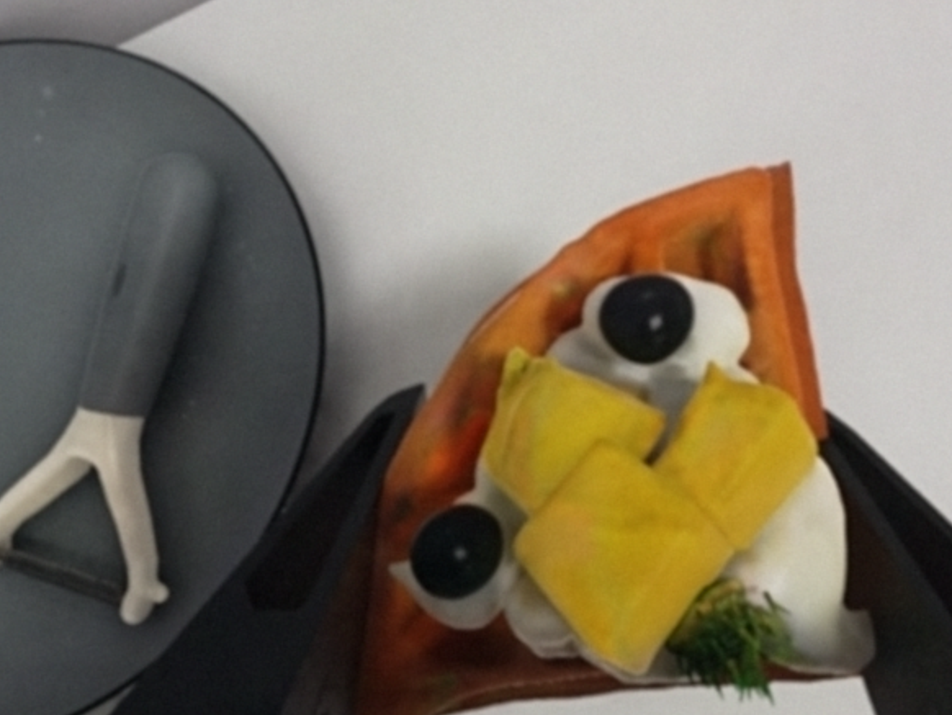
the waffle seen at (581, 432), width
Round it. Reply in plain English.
The waffle seen at (581, 432) has a width of 7 centimeters.
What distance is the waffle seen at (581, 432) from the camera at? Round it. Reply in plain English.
The waffle seen at (581, 432) is at a depth of 7 centimeters.
